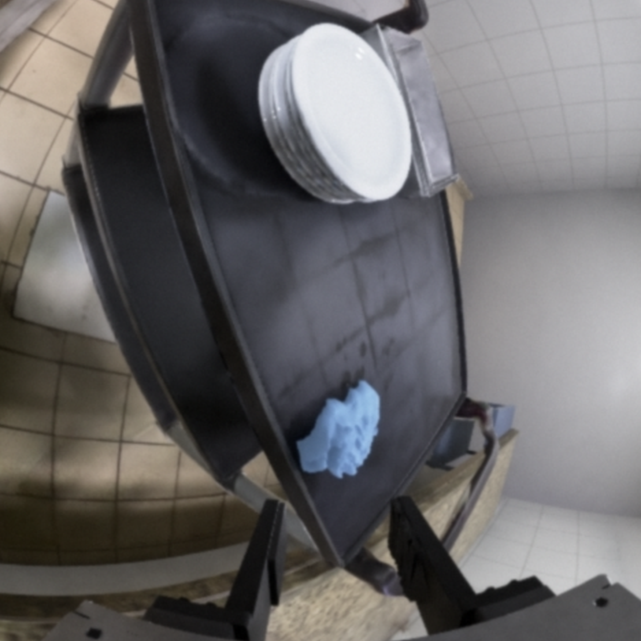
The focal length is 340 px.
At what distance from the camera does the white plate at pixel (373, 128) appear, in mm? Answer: 337
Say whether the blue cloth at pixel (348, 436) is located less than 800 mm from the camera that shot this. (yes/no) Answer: Yes.
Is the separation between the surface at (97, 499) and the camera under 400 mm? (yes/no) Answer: No.
